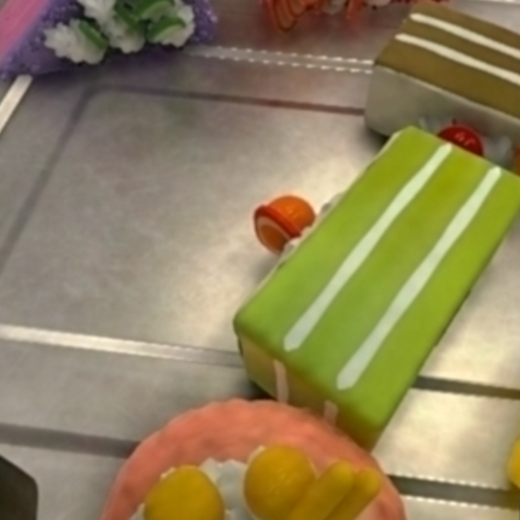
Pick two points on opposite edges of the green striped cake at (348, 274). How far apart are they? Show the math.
Real size ≈ 6.7 cm
Edge pixels: (273, 396), (434, 136)
Size in pixels = √((434 - 273)² + (396 - 136)²) = 306 px
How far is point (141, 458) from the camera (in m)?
0.089
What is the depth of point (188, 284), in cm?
13.6
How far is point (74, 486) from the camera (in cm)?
10.8
